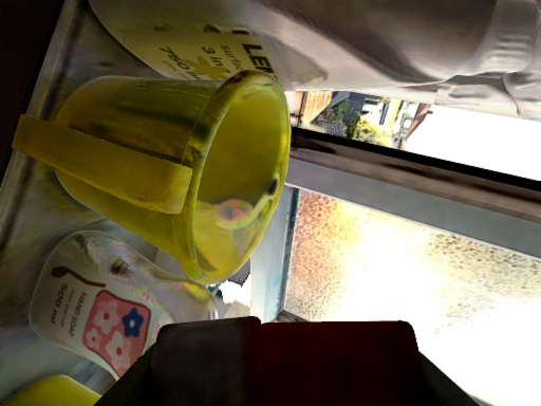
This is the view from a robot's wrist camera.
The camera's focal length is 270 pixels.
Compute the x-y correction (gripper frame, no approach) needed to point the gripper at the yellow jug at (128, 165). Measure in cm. 6.2 left and 4.9 up
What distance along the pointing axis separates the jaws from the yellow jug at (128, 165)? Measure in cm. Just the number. 4.8
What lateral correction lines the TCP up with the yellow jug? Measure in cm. 6.2 left
